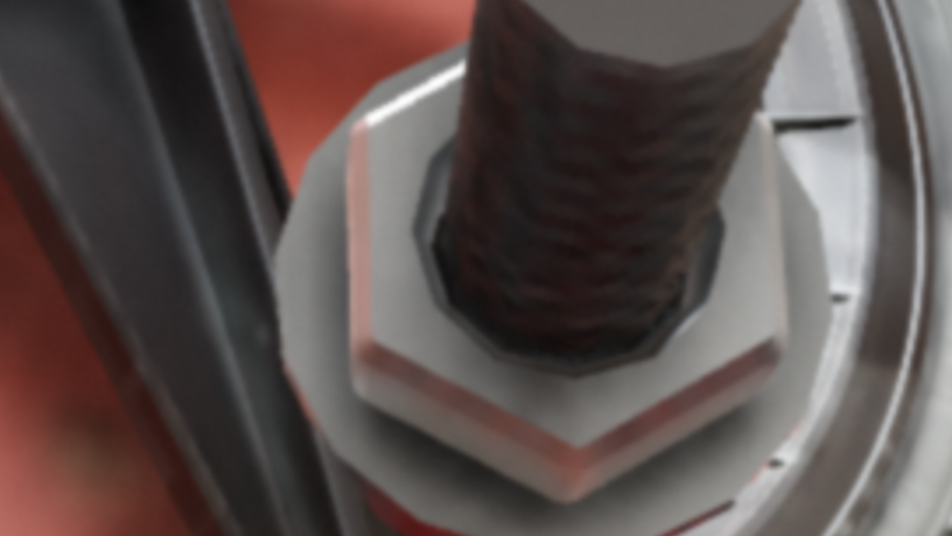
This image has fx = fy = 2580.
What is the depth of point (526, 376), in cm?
8.5
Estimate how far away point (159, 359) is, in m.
0.378
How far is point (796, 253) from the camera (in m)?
0.092
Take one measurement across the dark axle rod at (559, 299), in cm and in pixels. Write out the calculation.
Physical size ≈ 2.0 cm
Opposite edges: (280, 305), (832, 295)
Apparent size = √((832 - 280)² + (305 - 295)²) = 552 px
